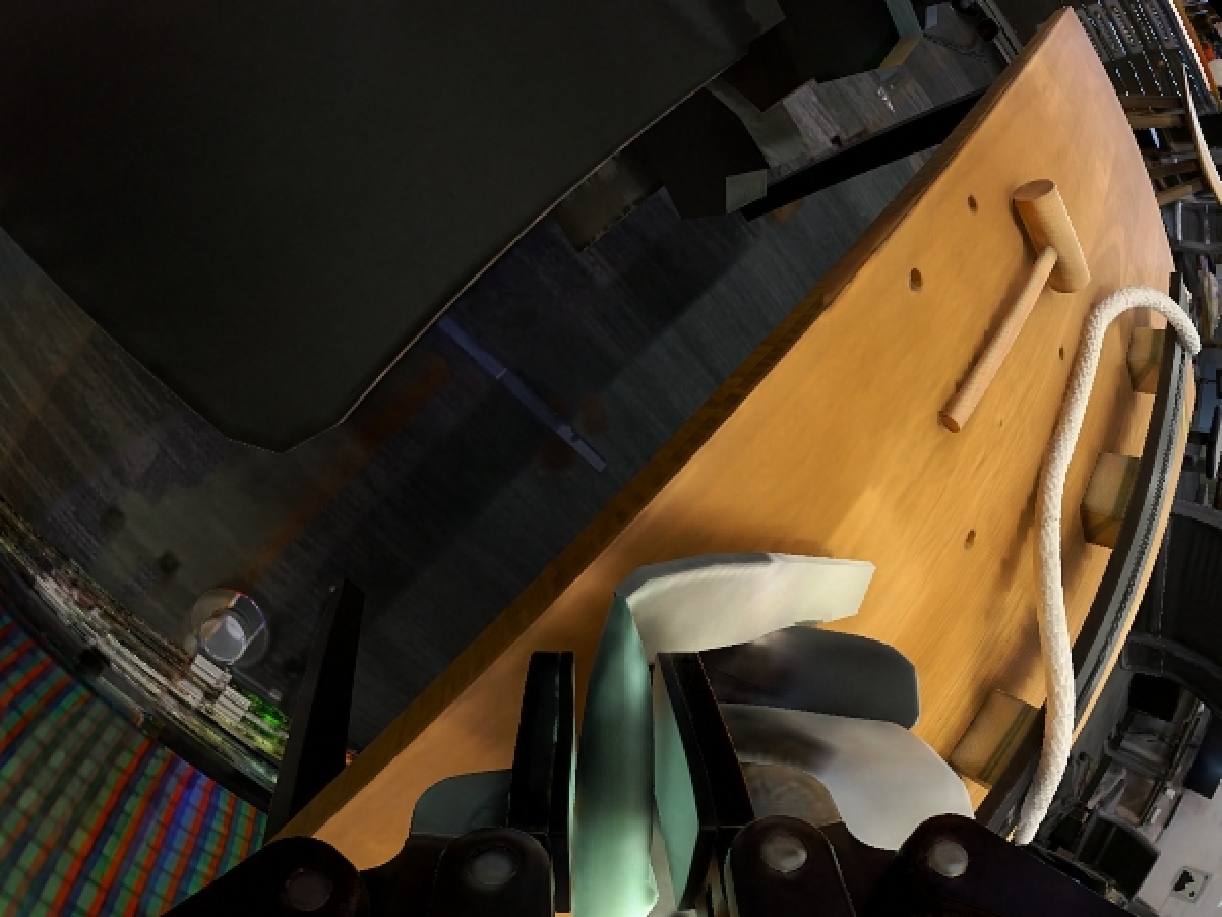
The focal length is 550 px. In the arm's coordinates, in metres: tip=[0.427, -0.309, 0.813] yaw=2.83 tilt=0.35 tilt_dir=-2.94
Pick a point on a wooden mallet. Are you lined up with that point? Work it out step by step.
Wooden mallet: pixel (1033, 196)
Going straight down, the gripper lands at: (422, 438)
Offset right in the image ≈ 0.277 m
Offset up in the image ≈ 0.180 m
Image right, in the arm's axes = (cos(yaw), sin(yaw)) = (cos(2.83), sin(2.83)) = (-0.952, 0.307)
Image up, in the arm's axes = (-sin(yaw), cos(yaw)) = (-0.307, -0.952)
Move = offset right × image right + offset up × image up = 0.277 × (-0.952, 0.307) + 0.180 × (-0.307, -0.952) = (-0.319, -0.086) m
New position = tip + move = (0.427, -0.309) + (-0.319, -0.086) = (0.108, -0.395) m
Length of the move = √((-0.319)² + (-0.086)²) = 0.330 m
Lined up (within 0.02 m)? 0.330 ≥ 0.02, so no
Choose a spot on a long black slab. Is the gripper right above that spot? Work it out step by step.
Long black slab: pixel (1115, 519)
Going straight down, the gripper lands at: (422, 438)
Offset right in the image ≈ 0.403 m
Offset up in the image ≈ -0.008 m
Image right, in the arm's axes = (cos(yaw), sin(yaw)) = (cos(2.83), sin(2.83)) = (-0.952, 0.307)
Image up, in the arm's axes = (-sin(yaw), cos(yaw)) = (-0.307, -0.952)
Move = offset right × image right + offset up × image up = 0.403 × (-0.952, 0.307) + (-0.008) × (-0.307, -0.952) = (-0.381, 0.131) m
New position = tip + move = (0.427, -0.309) + (-0.381, 0.131) = (0.046, -0.178) m
Length of the move = √((-0.381)² + 0.131²) = 0.403 m
Lined up (within 0.02 m)? 0.403 ≥ 0.02, so no
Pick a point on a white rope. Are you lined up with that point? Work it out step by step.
White rope: pixel (1056, 663)
Going straight down, the gripper lands at: (422, 438)
Offset right in the image ≈ 0.263 m
Offset up in the image ≈ -0.069 m
Image right, in the arm's axes = (cos(yaw), sin(yaw)) = (cos(2.83), sin(2.83)) = (-0.952, 0.307)
Image up, in the arm's axes = (-sin(yaw), cos(yaw)) = (-0.307, -0.952)
Move = offset right × image right + offset up × image up = 0.263 × (-0.952, 0.307) + (-0.069) × (-0.307, -0.952) = (-0.229, 0.146) m
New position = tip + move = (0.427, -0.309) + (-0.229, 0.146) = (0.198, -0.163) m
Length of the move = √((-0.229)² + 0.146²) = 0.272 m
Lined up (within 0.02 m)? 0.272 ≥ 0.02, so no
